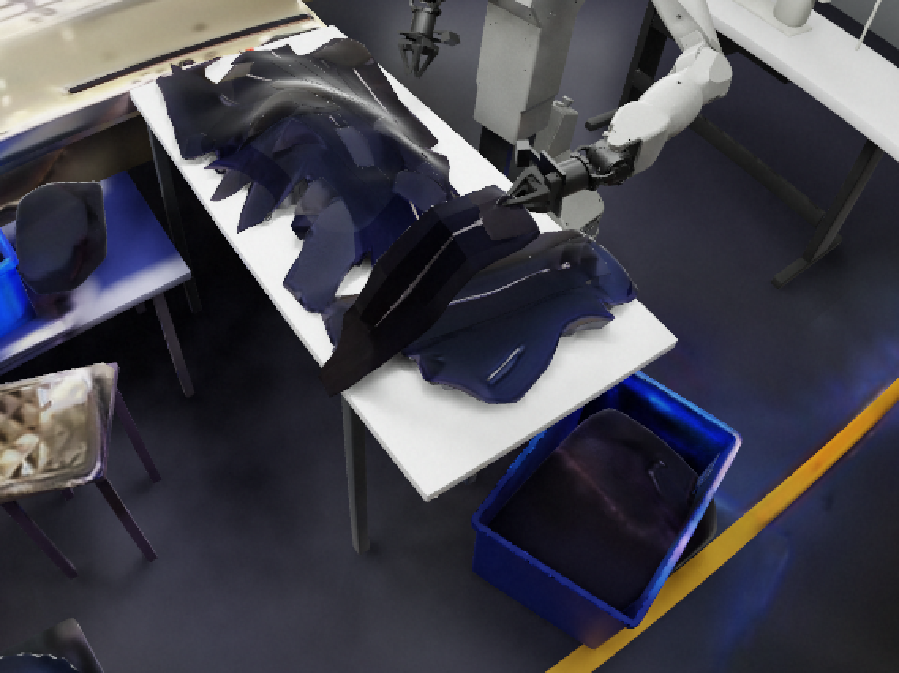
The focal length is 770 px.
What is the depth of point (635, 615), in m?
1.696
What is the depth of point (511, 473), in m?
1.873
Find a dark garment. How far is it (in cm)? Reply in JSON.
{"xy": [432, 239], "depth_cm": 120.6}
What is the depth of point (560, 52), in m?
1.944
